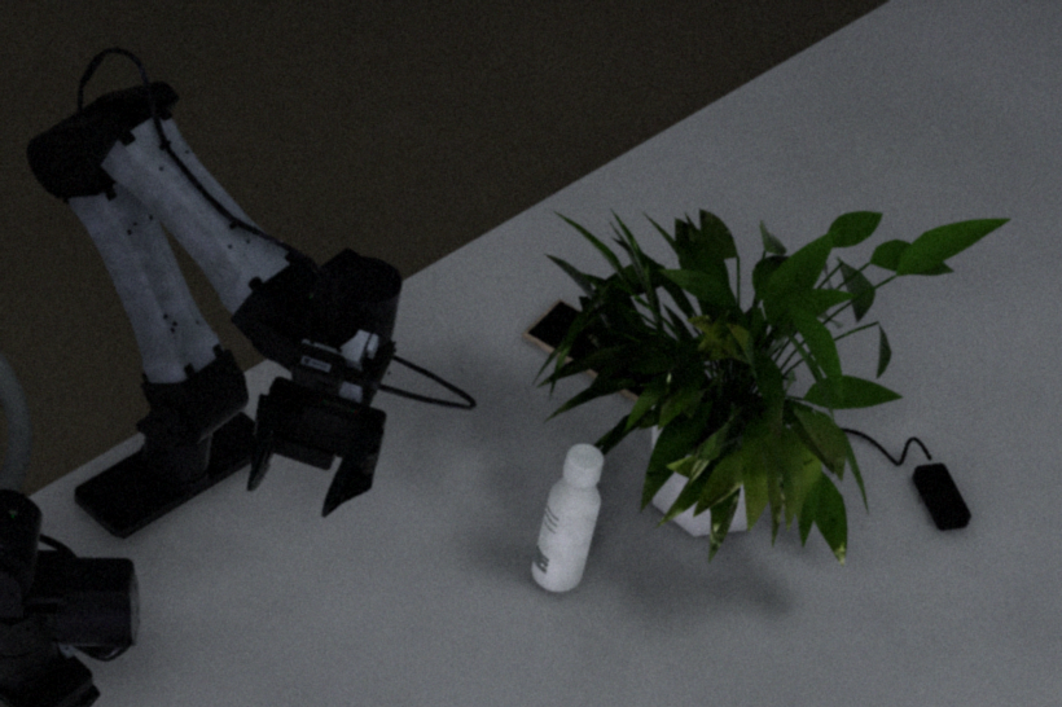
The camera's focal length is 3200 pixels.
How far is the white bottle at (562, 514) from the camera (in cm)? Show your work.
Actual span ≈ 4.9 cm
Edges: (545, 510), (595, 524)
Apparent span = √((595 - 545)² + (524 - 510)²) = 52 px
Depth = focal length · actual span / apparent span = 3200 · 4.9 / 52 = 301.5 cm
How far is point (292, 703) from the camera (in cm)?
290.8
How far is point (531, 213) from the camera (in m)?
3.439
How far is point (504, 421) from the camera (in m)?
3.211
